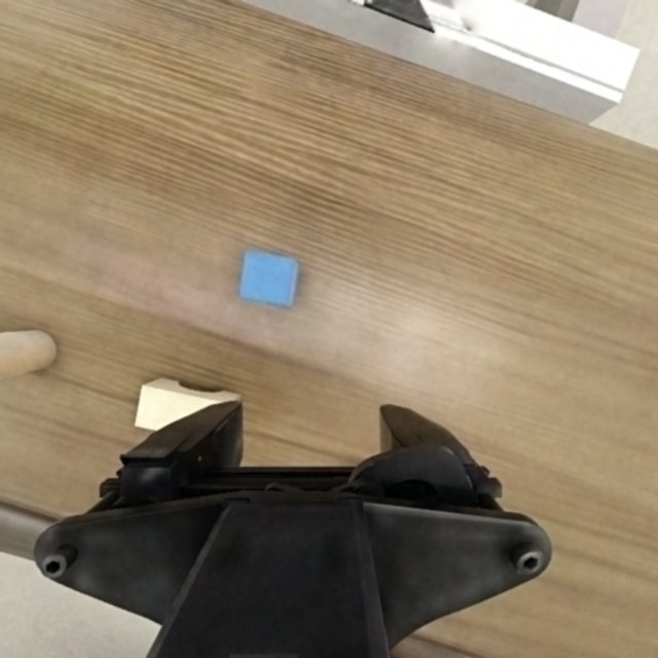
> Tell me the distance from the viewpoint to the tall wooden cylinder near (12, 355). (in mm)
222 mm
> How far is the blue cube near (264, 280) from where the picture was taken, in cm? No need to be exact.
20 cm
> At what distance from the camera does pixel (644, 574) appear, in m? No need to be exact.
0.27 m
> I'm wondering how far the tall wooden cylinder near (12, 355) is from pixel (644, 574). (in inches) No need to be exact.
19 in
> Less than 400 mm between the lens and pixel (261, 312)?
Yes
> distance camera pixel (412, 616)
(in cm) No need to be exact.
7 cm
